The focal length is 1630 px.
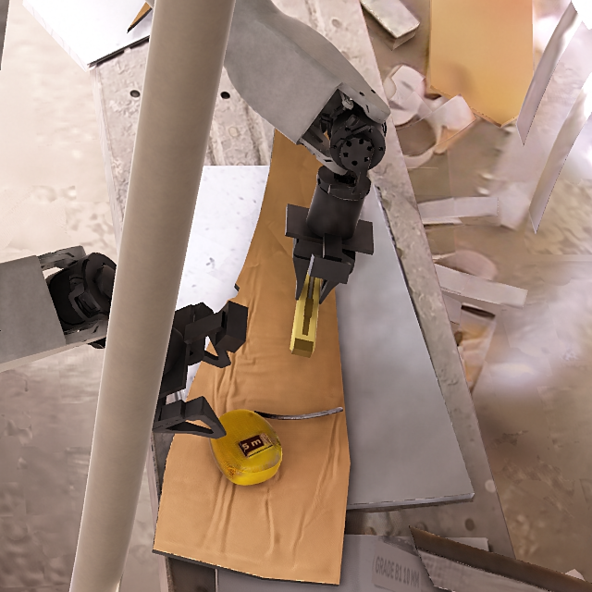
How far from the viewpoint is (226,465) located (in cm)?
178.0

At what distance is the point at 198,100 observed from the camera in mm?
869

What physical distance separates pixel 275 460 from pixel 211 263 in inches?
11.84

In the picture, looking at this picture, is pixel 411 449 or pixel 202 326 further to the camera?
pixel 411 449

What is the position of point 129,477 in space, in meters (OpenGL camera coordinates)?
(-0.120, -0.132, -1.180)

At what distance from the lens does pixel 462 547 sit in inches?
71.44

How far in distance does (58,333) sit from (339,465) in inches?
17.32

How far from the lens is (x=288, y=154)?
6.825 feet

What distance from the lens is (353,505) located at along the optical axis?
1.83m

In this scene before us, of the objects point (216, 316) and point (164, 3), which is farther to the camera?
point (216, 316)

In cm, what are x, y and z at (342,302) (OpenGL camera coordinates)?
(5.7, -0.8, -198.6)

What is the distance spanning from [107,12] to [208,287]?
46.0cm

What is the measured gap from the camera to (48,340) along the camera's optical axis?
1.53 metres

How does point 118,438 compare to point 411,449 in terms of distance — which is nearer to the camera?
point 118,438

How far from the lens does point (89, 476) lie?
1.20 metres

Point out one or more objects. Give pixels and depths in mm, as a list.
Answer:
- yellow tape measure [255,455]: 1783 mm

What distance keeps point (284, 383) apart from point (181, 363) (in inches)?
10.74

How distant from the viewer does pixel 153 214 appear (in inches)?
36.98
